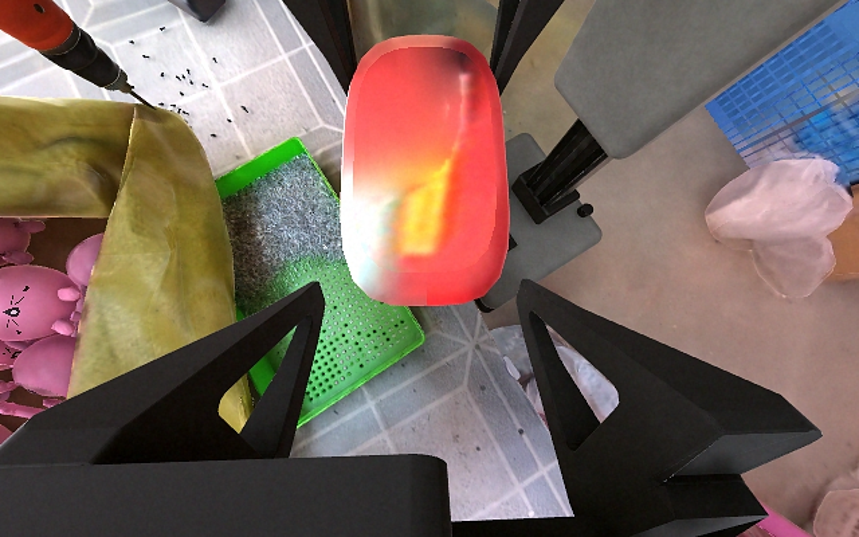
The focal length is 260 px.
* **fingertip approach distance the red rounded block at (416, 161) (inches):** 1.9
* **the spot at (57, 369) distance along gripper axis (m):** 0.037
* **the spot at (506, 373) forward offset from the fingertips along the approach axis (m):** 0.056
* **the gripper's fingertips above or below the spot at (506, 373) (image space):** above
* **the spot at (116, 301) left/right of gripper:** left
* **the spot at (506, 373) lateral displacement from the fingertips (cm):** right: 8.4
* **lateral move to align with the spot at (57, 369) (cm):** left: 29.1
